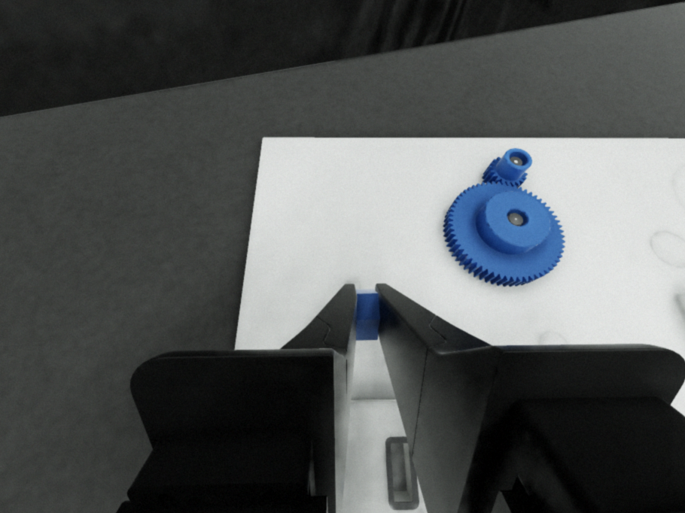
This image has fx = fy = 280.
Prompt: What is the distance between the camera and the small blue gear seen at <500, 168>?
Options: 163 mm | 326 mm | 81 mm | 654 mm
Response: 163 mm

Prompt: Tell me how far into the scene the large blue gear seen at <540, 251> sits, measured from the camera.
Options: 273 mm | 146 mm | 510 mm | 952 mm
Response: 146 mm

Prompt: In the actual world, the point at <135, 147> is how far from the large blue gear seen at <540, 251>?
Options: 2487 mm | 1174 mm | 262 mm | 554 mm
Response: 262 mm

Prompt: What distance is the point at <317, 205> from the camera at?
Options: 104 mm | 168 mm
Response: 168 mm

